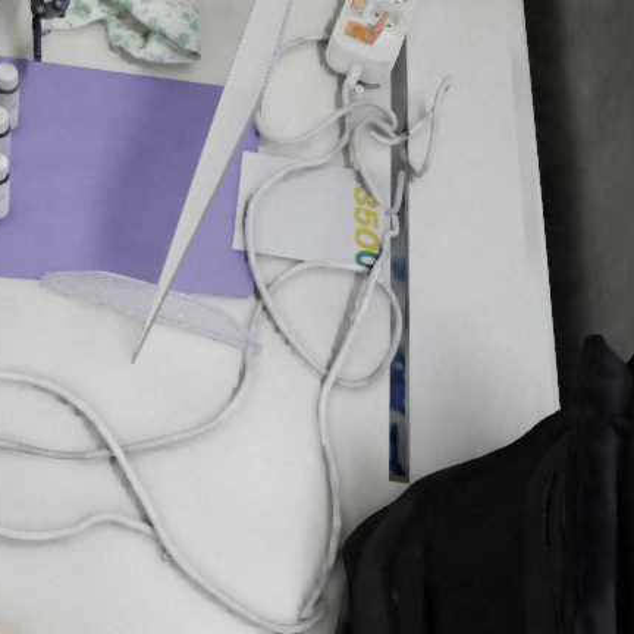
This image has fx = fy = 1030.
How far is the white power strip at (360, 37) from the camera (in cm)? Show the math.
Actual size ≈ 7.5 cm
Opposite edges: (333, 28), (399, 51)
Size in the image = √((399 − 333)² + (51 − 28)²) = 70 px
Distance = focal length × actual size ÷ size in the image = 1030 × 7.5 ÷ 70 = 110.4 cm
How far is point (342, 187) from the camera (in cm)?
106.0
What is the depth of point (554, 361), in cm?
102.6
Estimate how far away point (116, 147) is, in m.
1.029
